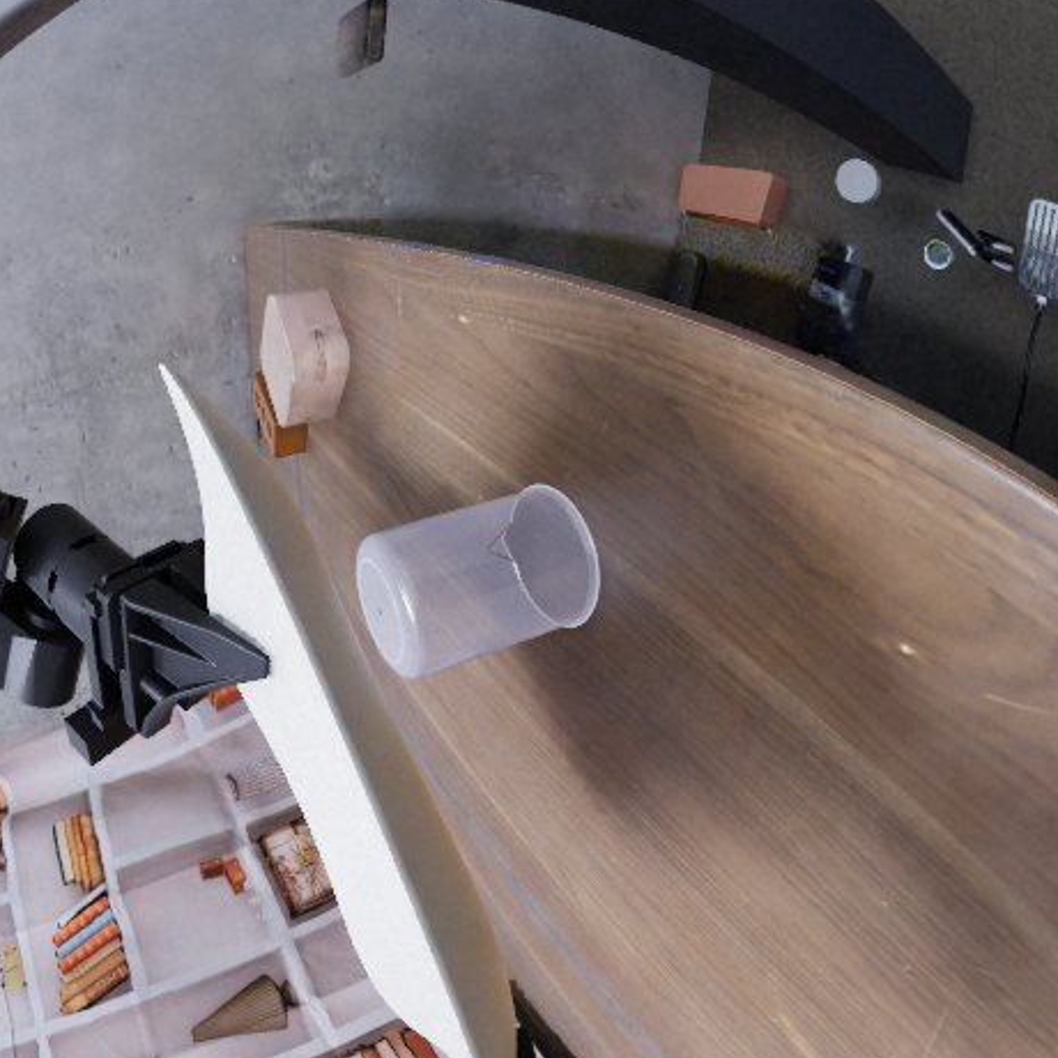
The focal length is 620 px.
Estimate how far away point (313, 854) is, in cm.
74.3
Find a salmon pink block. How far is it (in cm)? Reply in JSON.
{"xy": [732, 187], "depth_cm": 89.2}
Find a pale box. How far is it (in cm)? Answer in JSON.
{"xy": [295, 334], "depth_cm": 45.0}
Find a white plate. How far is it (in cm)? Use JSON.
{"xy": [449, 967], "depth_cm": 7.9}
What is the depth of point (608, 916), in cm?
38.4
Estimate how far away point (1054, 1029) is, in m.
0.123
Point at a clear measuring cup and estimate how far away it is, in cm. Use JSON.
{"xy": [422, 587], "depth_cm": 24.6}
